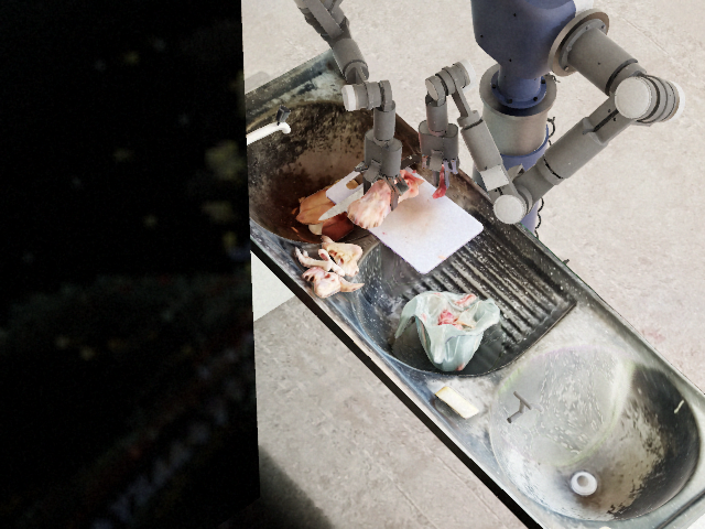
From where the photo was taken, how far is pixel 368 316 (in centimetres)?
439.5

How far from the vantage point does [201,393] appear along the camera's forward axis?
440.8 centimetres

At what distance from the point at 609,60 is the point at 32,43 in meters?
1.457

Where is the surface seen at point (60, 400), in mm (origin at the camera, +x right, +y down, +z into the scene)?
(-618, 288, 4026)

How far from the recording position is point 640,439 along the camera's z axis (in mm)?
4262

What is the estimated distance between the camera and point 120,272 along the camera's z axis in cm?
386.9

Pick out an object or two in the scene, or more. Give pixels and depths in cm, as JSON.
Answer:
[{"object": "pink raw meat", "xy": [364, 213], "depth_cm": 436.9}, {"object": "green plastic bag", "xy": [444, 343], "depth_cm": 426.3}, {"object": "yellow soap bar", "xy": [442, 393], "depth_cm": 414.3}]

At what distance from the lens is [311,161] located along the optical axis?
15.589 ft

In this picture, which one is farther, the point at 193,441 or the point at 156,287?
the point at 193,441

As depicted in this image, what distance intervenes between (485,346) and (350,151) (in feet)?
2.229

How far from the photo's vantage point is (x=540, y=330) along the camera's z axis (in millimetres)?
4333

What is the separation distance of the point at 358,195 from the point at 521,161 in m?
0.444

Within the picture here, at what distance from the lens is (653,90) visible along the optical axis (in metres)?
4.106

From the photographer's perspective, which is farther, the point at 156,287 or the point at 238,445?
the point at 238,445

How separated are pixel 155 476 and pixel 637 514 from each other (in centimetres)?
115.6

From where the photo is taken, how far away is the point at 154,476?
4515 mm

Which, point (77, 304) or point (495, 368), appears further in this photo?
point (495, 368)

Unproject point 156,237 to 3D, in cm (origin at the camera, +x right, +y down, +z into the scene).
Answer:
(-39.8, -5.5, 387.4)
